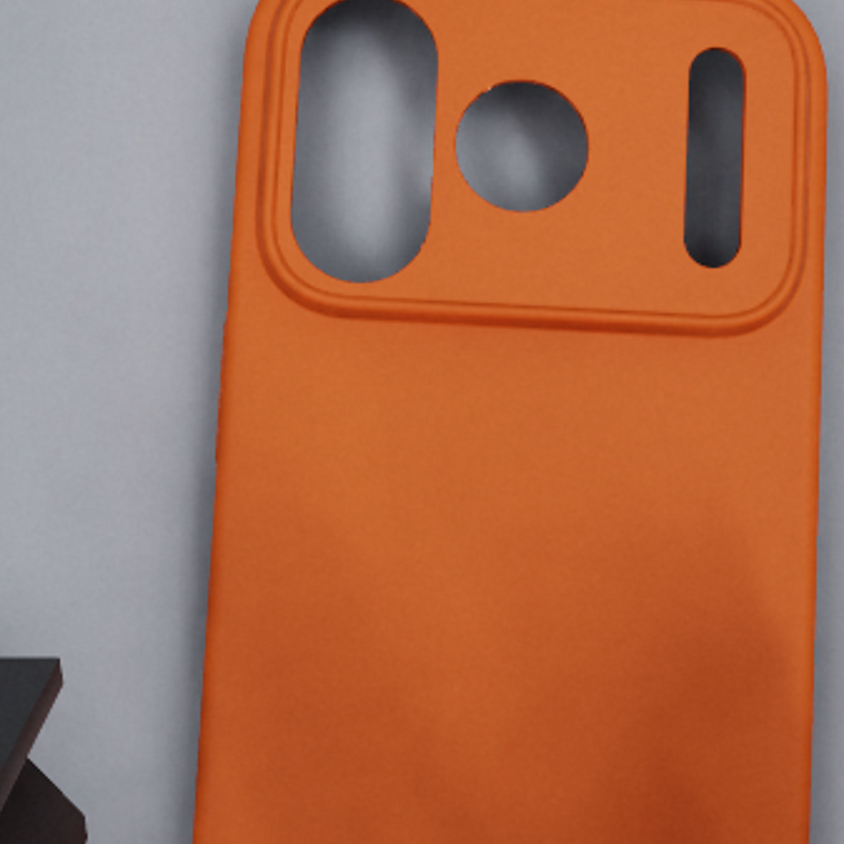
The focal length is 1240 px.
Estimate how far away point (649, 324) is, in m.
0.153
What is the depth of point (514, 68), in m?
0.155
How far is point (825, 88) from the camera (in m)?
0.160
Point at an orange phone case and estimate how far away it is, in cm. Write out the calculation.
Pixel: (547, 442)
Endpoints: (218, 430), (818, 446)
Size in pixels = sqrt((818 - 218)^2 + (446 - 430)^2) = 600 px
Physical size: about 7.4 cm
Depth = focal length * physical size / size in pixels = 1240 * 7.4 / 600 = 15.3 cm
